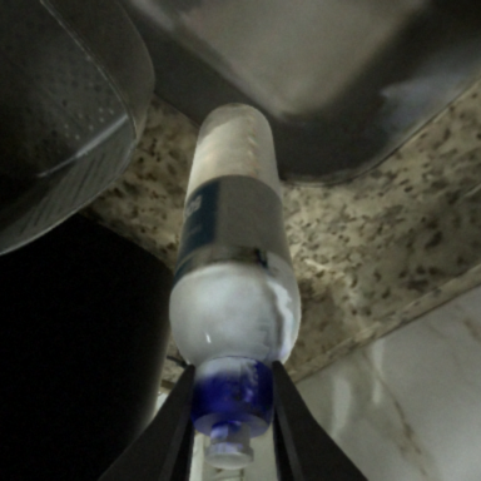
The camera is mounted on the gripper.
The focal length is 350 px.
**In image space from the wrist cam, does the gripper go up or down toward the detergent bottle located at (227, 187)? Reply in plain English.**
Move up in the image.

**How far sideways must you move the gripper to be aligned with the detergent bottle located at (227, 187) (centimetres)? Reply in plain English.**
About 0.4 cm left, I think.

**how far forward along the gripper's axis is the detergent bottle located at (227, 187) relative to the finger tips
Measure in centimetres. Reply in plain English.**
The detergent bottle located at (227, 187) is 7.0 cm ahead.

